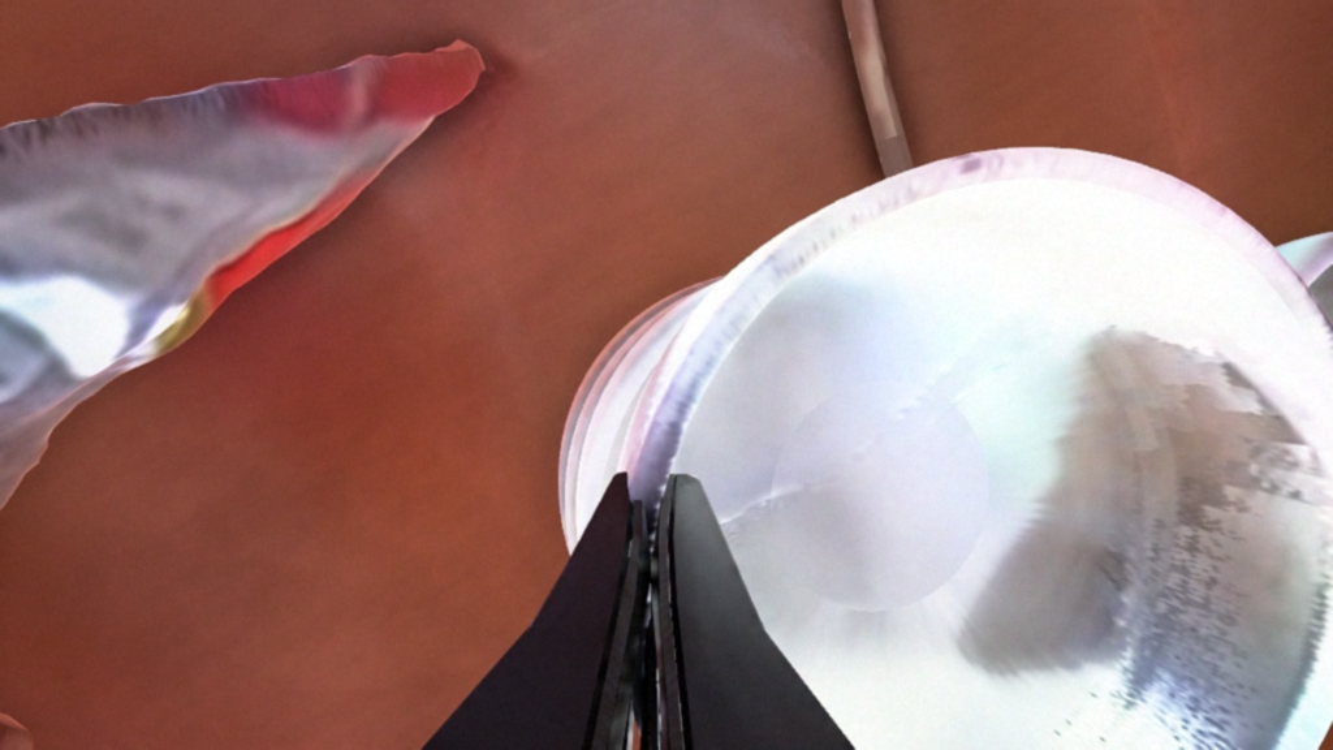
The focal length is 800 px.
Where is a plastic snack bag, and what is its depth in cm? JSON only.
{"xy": [130, 245], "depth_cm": 16.3}
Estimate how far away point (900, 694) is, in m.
0.154
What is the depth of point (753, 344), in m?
0.142
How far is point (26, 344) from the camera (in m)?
0.157
